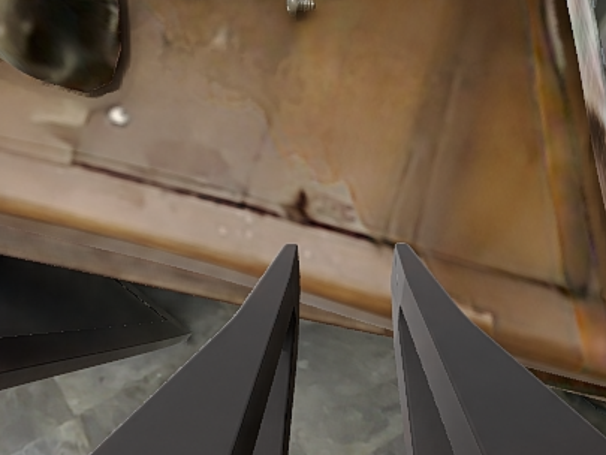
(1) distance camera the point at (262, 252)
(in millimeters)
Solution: ~166 millimeters
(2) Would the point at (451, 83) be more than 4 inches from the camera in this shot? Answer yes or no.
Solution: yes
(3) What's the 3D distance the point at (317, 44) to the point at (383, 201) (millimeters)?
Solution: ~67 millimeters
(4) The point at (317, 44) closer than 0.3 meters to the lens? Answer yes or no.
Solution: yes
